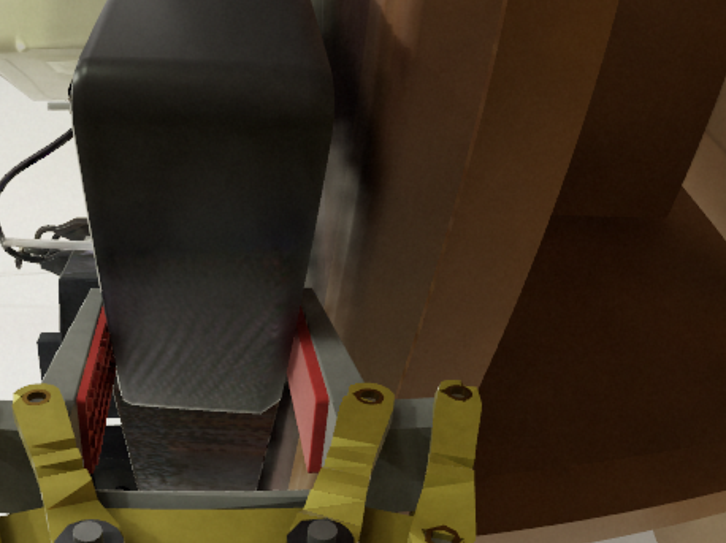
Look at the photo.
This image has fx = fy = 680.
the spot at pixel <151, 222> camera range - 13.5 centimetres
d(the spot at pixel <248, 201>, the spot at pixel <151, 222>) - 2.1 centimetres
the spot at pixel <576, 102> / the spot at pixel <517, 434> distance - 41.9 centimetres
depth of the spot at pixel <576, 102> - 27.2 centimetres
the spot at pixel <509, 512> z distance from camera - 54.2 centimetres
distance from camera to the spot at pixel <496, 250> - 32.1 centimetres
